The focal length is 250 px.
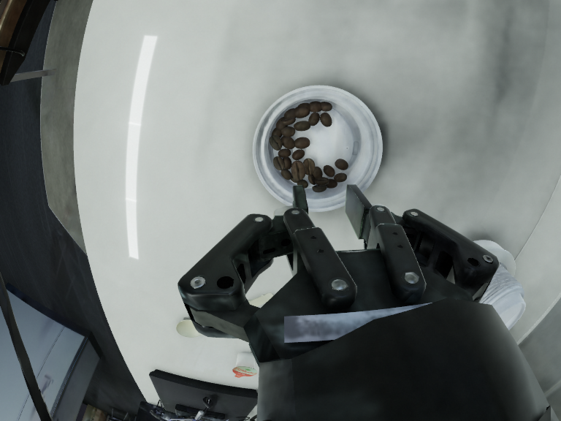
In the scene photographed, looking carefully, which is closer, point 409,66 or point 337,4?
point 337,4

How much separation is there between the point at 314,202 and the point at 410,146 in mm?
96

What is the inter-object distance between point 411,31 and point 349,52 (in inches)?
2.30

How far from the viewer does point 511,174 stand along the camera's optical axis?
0.627 ft

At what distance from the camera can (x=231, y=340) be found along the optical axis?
0.31 meters

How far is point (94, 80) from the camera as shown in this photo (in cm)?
14.6

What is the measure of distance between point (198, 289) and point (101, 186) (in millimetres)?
192

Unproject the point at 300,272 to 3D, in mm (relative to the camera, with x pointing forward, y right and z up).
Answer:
(88, 7, -23)

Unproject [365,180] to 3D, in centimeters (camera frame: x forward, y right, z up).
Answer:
(18.1, 6.6, 2.3)

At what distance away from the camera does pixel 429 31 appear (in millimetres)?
134

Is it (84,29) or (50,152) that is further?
(50,152)

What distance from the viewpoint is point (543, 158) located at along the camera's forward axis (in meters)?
0.18

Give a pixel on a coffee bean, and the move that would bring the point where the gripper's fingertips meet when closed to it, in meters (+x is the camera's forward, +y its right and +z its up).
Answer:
(296,166), offset (0.007, -0.019, 0.022)

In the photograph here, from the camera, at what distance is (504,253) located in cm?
20.1

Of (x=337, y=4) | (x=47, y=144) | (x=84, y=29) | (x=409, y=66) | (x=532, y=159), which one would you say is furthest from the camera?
(x=47, y=144)

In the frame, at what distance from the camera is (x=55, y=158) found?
39.20 inches

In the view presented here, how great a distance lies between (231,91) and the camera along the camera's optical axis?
0.16 m

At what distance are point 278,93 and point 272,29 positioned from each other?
0.05m

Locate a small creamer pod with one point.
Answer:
(245, 366)
